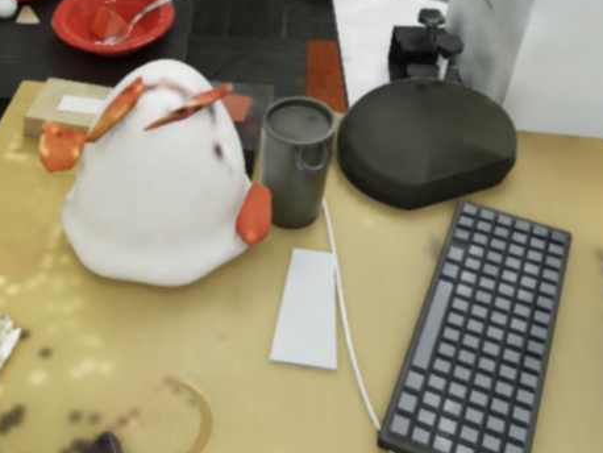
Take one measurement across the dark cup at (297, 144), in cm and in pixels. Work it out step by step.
True size ≈ 15.0 cm
Edges: (294, 229), (300, 96)
Apparent size = √((300 − 294)² + (229 − 96)²) = 133 px
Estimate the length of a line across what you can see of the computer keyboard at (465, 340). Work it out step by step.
True size ≈ 12.5 cm
Edges: (416, 325), (547, 365)
Apparent size = √((547 − 416)² + (365 − 325)²) = 137 px
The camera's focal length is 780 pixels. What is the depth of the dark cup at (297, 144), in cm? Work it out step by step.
Depth = focal length × true size ÷ apparent size = 780 × 15.0 ÷ 133 = 88.0 cm
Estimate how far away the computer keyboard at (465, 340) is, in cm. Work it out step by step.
Depth = focal length × true size ÷ apparent size = 780 × 12.5 ÷ 137 = 71.2 cm
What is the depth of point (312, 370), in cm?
75.6
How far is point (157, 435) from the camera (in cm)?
70.9
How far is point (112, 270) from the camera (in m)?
0.790
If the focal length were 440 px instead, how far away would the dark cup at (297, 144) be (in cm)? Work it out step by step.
Depth = focal length × true size ÷ apparent size = 440 × 15.0 ÷ 133 = 49.6 cm
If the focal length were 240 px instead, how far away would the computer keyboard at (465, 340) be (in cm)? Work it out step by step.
Depth = focal length × true size ÷ apparent size = 240 × 12.5 ÷ 137 = 21.9 cm
